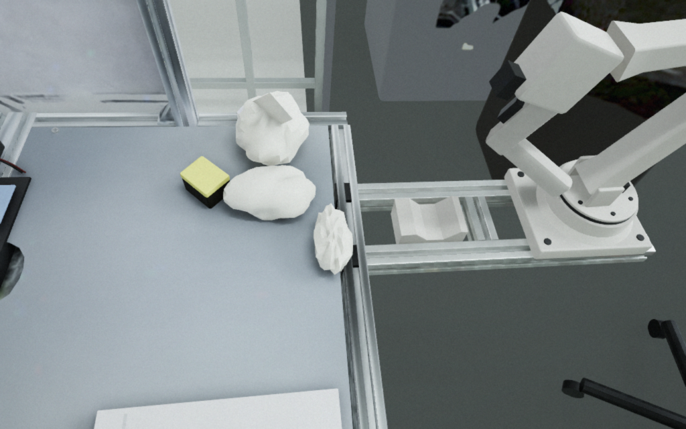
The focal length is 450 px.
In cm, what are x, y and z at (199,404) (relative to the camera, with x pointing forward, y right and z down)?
(44.4, -14.1, 18.7)

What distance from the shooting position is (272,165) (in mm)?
600

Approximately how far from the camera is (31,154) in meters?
0.629

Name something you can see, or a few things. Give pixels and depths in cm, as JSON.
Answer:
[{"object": "small crumpled paper", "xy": [334, 234], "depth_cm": 53.9}, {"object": "yellow black sponge", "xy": [200, 174], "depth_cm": 58.5}, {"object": "large crumpled paper", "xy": [275, 139], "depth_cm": 59.0}]

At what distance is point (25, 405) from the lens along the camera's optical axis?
451 mm

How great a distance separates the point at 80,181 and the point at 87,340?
230 mm

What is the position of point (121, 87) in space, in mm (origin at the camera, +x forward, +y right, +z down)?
(670, -329, -188)

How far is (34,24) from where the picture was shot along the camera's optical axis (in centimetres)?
57.8

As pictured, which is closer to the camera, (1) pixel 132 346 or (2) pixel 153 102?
(1) pixel 132 346

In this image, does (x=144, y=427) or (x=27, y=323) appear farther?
(x=27, y=323)

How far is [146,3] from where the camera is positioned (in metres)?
0.517

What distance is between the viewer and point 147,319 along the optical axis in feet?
1.670

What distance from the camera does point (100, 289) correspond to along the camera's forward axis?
525mm

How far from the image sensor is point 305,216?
602mm

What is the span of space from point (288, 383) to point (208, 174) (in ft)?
0.918

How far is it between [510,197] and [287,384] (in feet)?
1.333

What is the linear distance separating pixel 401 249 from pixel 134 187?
368mm

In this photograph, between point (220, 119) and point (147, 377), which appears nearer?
point (147, 377)
